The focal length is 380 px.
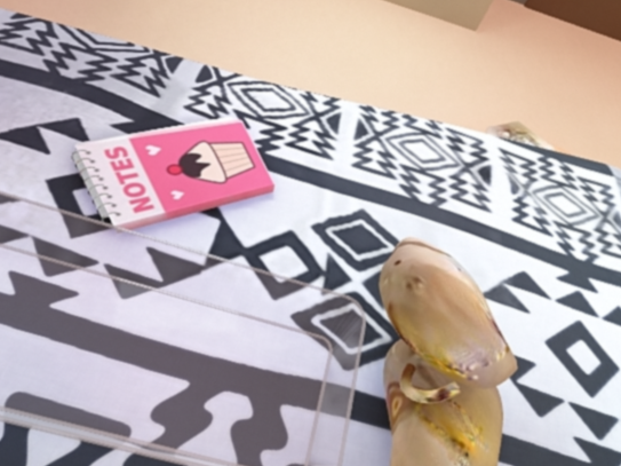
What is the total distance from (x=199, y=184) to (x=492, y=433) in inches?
10.12

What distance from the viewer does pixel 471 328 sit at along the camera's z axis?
0.575 feet

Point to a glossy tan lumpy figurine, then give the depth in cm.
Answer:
(445, 449), 18.0 cm

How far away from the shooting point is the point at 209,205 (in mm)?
297

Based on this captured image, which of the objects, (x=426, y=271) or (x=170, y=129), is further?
(x=170, y=129)

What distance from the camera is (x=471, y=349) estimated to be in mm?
170

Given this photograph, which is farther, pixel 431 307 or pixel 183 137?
pixel 183 137

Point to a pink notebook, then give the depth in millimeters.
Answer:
(157, 181), 293 millimeters

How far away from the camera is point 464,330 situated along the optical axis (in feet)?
0.570

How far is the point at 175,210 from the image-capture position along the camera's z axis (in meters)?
0.283

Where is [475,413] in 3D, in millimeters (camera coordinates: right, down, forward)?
(91, 100, 197)

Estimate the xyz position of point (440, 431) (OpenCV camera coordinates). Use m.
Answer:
(0.067, 0.101, 0.183)

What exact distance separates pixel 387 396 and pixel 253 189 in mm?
182

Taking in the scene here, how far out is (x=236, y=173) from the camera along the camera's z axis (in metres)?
0.310

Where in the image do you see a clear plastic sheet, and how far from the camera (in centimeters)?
(204,371), 23.6 centimeters

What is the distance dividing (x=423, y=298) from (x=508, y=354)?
0.166ft

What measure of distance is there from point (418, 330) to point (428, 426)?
0.170ft

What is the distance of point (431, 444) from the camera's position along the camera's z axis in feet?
0.591

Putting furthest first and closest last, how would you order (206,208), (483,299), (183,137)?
(183,137)
(206,208)
(483,299)

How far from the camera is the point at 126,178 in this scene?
28.9 cm
